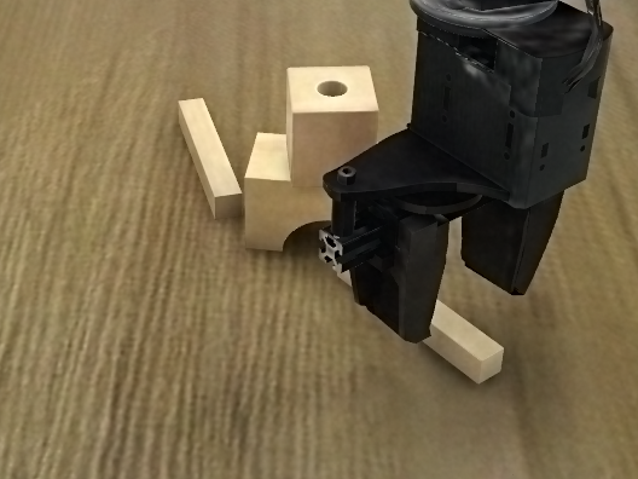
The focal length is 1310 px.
Relative to the camera, is the surface at <36, 293> nearer than the surface at <462, 130>? Return a boolean.
False
Where along the depth axis is the surface at <303, 379>, counting from the camera (centimetres)? Digits only.
41.3
Of the surface at <243, 287> and the surface at <285, 451>, which is a longer way from the camera?
surface at <243, 287>
For this image, determine the depth of the surface at <527, 373>. Measure in centimetres. Digits only.
41.8
Report the depth value at the surface at <419, 237>. Measure in centimetres. Digits only.
36.6
